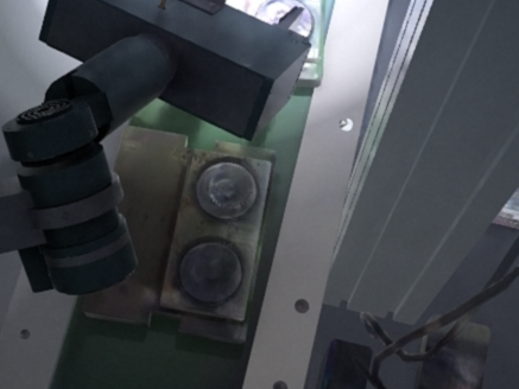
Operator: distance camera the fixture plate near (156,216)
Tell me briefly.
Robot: The depth is 82.2 cm.
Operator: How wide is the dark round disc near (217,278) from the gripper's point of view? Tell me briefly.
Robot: Best guess: 4.4 cm.
